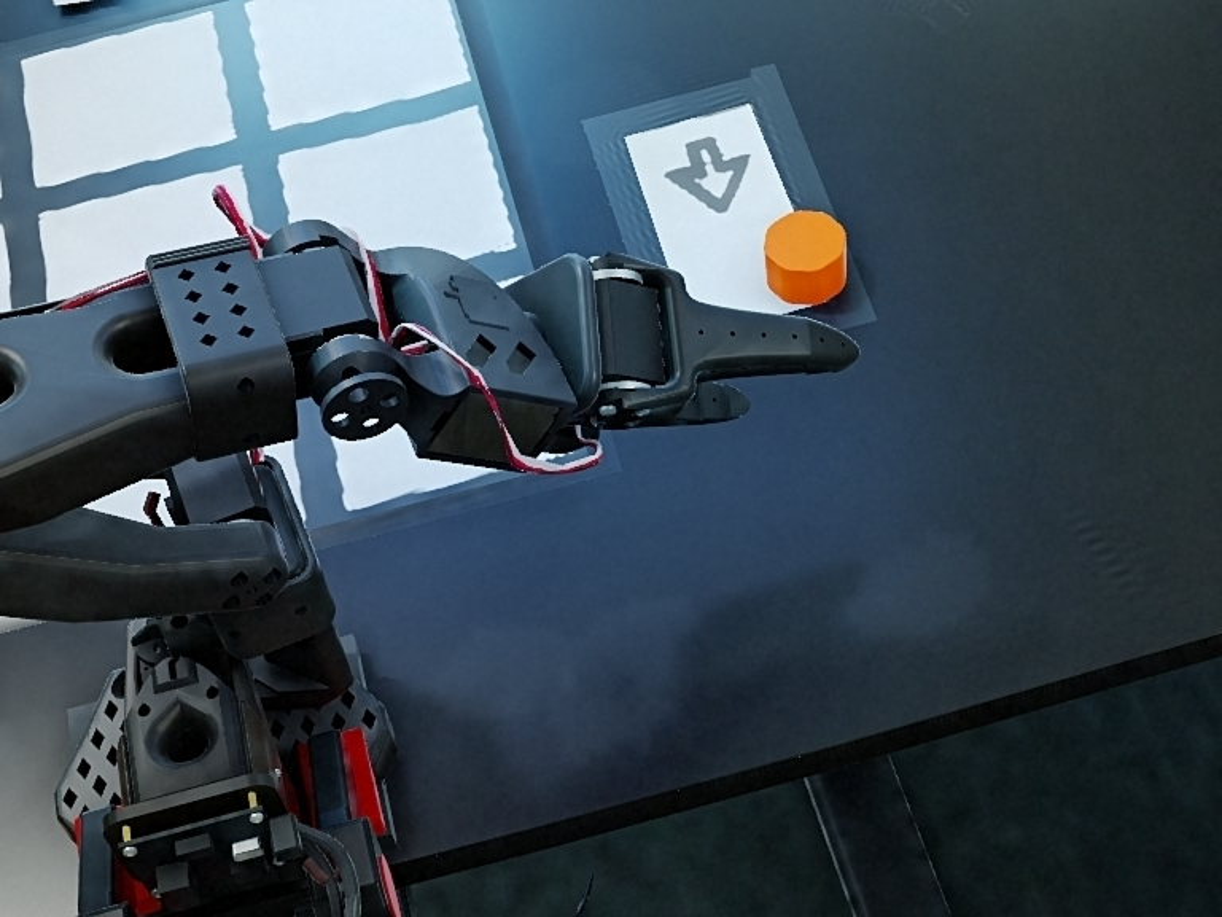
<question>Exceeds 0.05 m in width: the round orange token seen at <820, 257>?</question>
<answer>No</answer>
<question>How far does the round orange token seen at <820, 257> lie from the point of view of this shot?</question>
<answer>Around 0.788 m</answer>
